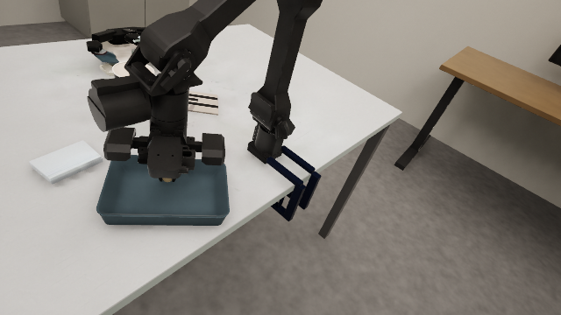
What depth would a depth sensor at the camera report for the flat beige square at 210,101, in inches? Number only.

34.7

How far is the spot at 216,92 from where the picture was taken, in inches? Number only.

36.9

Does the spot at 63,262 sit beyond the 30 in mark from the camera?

No.

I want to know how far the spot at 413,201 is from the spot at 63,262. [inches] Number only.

73.9

